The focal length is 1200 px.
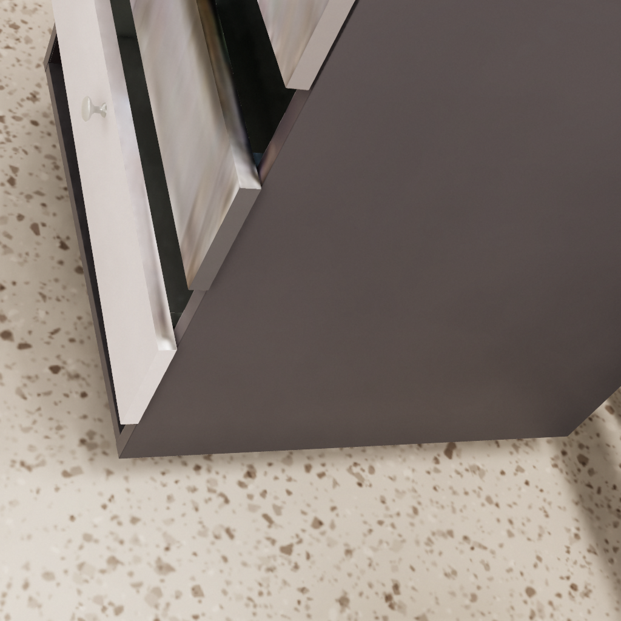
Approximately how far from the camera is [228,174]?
0.96m

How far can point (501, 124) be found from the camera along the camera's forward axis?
3.155ft

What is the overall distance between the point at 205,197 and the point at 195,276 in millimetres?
69

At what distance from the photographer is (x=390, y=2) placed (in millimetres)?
817

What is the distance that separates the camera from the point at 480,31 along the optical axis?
86.4cm

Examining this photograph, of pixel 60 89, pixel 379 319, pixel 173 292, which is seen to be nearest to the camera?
pixel 379 319

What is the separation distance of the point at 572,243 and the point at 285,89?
32.2 centimetres

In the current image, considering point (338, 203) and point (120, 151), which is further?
point (120, 151)

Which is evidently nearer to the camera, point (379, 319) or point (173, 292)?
point (379, 319)

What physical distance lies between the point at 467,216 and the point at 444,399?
0.35 meters

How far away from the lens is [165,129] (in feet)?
3.58

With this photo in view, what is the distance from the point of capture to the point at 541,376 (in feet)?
4.50

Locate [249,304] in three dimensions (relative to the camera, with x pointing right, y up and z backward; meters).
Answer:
(-0.055, 0.005, -1.089)

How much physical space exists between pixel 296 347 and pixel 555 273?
0.26 m

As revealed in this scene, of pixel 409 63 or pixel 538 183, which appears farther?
pixel 538 183

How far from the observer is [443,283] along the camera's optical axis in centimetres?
114.4

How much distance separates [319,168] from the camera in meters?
0.95

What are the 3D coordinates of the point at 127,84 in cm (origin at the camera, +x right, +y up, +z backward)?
(-22.3, 27.4, -146.3)

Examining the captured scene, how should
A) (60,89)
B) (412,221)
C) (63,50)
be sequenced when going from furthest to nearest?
(60,89) > (63,50) > (412,221)

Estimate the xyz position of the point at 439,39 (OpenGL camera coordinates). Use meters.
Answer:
(0.092, 0.193, -0.860)

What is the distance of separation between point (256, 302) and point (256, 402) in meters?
0.19

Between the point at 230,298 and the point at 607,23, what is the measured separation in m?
0.40

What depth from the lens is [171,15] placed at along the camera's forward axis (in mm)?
1077
